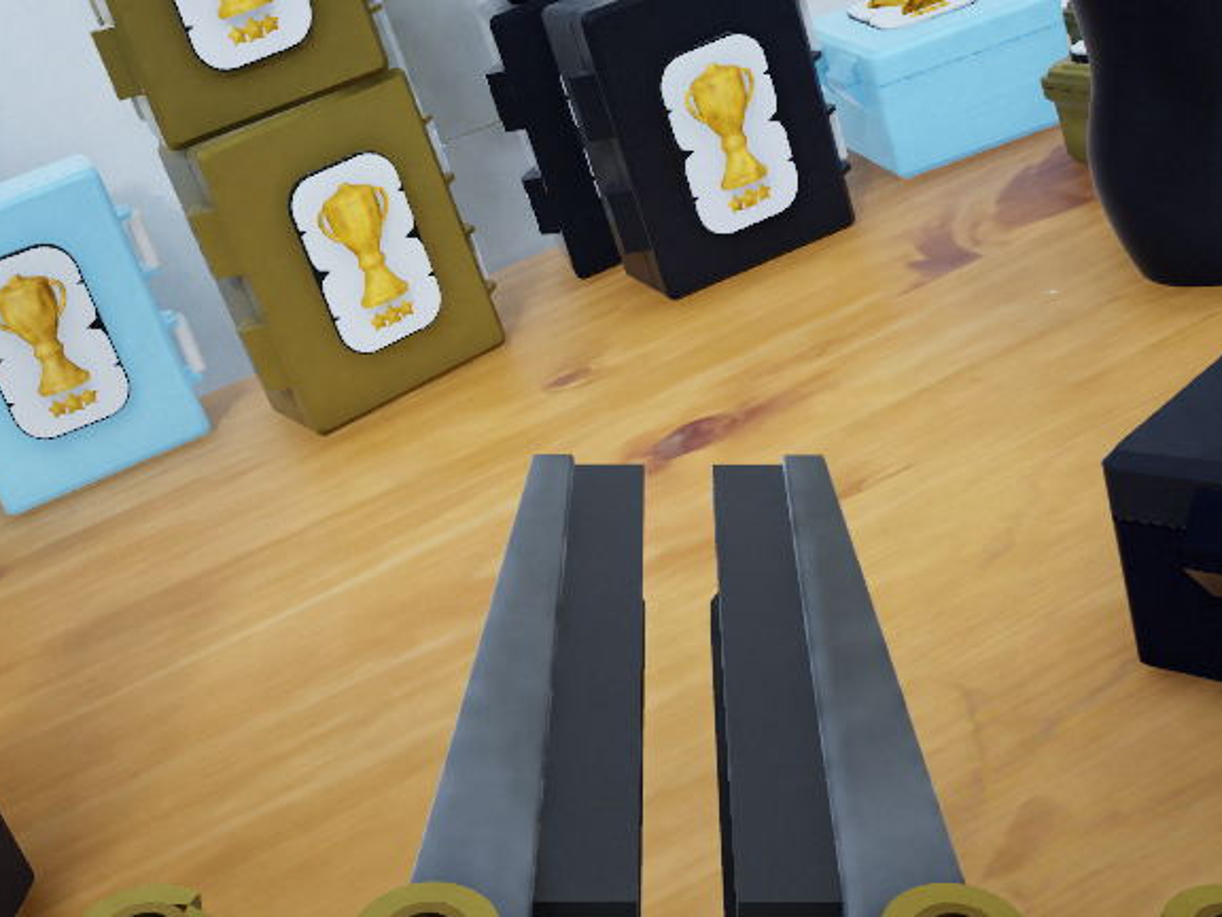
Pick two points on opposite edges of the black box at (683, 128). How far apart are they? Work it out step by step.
Actual size ≈ 10.0 cm
Edges: (587, 160), (820, 84)
Size in the image = √((820 - 587)² + (160 - 84)²) = 245 px
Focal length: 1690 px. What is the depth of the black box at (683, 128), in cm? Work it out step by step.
Distance = focal length × actual size / size in the image = 1690 × 10.0 / 245 = 69.0 cm
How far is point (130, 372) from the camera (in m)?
0.696
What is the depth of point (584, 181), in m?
0.737
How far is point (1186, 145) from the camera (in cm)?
52.0
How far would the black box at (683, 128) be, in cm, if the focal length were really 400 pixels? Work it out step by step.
Distance = focal length × actual size / size in the image = 400 × 10.0 / 245 = 16.3 cm
